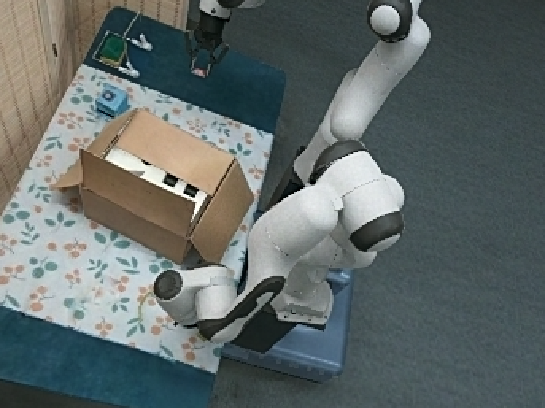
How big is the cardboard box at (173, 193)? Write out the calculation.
True size ≈ 50.3 cm
Edges: (86, 149), (238, 226)
Size in pixels = sqrt((238 - 86)^2 + (226 - 149)^2) = 170 px
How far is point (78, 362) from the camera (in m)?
1.282
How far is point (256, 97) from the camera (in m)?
1.805
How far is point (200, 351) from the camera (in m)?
1.375
